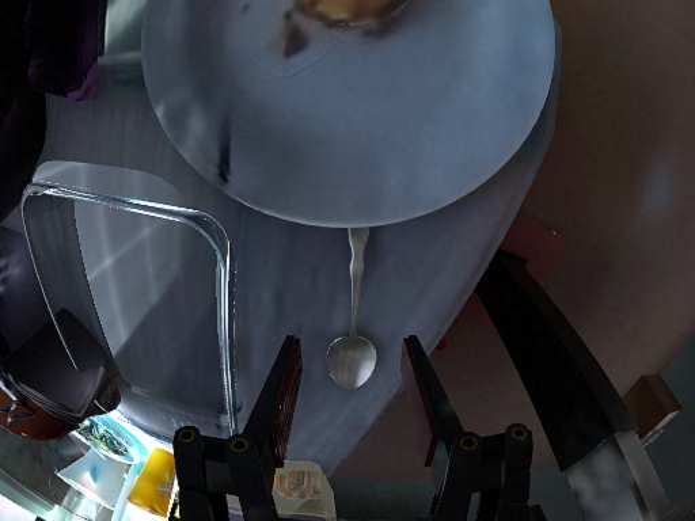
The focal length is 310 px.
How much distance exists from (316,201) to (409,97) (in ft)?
0.252

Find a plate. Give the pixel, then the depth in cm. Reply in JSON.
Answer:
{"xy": [261, 128], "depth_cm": 15.2}

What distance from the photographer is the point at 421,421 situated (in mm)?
109

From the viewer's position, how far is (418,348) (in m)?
0.147

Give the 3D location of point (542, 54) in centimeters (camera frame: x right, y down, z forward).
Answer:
(10.2, -10.8, 11.2)

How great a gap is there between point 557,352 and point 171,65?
0.808 metres

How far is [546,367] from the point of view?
0.595 meters

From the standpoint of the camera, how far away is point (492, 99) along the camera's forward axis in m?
0.134

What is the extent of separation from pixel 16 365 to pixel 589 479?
2.860 ft

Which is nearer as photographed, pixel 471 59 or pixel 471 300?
pixel 471 59

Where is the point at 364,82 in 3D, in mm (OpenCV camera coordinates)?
(9, -95, 144)

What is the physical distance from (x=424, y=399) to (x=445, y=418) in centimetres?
1.4

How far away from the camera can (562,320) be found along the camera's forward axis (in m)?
0.693

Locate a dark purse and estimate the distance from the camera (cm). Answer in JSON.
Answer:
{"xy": [40, 362], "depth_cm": 17.6}

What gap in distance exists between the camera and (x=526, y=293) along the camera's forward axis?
767mm

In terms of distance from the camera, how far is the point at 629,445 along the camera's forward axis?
33.6 cm

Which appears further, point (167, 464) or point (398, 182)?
point (167, 464)

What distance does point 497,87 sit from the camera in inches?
5.15

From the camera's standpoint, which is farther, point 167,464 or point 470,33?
point 167,464

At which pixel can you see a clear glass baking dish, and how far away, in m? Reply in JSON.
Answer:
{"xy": [107, 288], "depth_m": 0.214}
